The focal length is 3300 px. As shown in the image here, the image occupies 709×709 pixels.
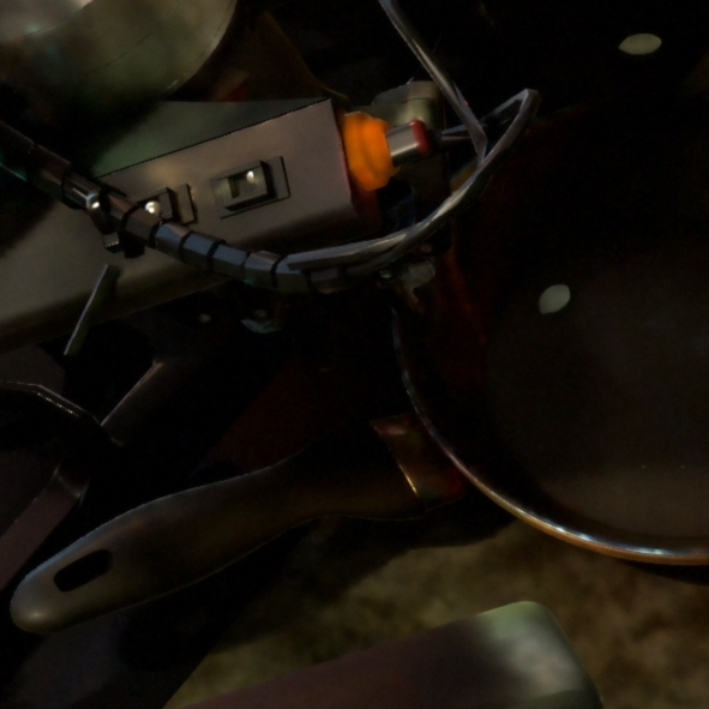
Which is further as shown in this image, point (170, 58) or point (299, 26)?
point (299, 26)

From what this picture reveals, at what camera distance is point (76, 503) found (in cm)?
113.0

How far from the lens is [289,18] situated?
128.8 cm

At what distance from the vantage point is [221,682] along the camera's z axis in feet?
3.680

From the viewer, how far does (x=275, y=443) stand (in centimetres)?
117.5

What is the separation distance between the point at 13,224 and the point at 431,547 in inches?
9.24

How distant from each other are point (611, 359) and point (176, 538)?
19.2cm

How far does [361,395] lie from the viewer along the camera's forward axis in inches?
46.67

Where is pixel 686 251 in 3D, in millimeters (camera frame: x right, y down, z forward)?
(123, -38, 1217)

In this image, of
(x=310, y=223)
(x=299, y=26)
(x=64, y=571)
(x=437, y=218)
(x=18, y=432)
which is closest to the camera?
(x=437, y=218)

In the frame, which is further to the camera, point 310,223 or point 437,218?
point 310,223

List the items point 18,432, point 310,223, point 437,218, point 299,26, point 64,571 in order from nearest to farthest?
point 437,218
point 310,223
point 64,571
point 18,432
point 299,26

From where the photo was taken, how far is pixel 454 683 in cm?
65.9

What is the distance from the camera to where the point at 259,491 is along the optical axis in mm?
1101

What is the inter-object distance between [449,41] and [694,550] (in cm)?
22.7

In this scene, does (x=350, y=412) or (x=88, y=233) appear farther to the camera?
(x=350, y=412)

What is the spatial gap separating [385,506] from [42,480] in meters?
0.132

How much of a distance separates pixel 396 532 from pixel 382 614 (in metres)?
0.034

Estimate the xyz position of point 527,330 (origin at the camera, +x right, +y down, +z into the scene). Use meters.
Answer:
(0.063, -0.009, 1.198)

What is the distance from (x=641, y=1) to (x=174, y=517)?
0.324 m

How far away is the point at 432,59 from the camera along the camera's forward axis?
93.2 centimetres

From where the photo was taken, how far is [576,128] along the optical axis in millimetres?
1214

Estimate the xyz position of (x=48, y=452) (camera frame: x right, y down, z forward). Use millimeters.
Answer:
(-109, 35, 1175)
